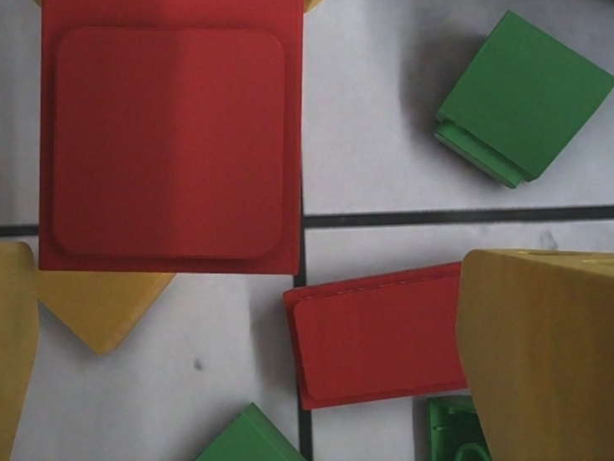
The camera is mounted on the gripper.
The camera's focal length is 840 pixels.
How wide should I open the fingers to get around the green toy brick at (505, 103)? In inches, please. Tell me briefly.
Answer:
1.2 inches wide.
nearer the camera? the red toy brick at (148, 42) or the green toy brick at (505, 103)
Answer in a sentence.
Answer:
The red toy brick is closest.
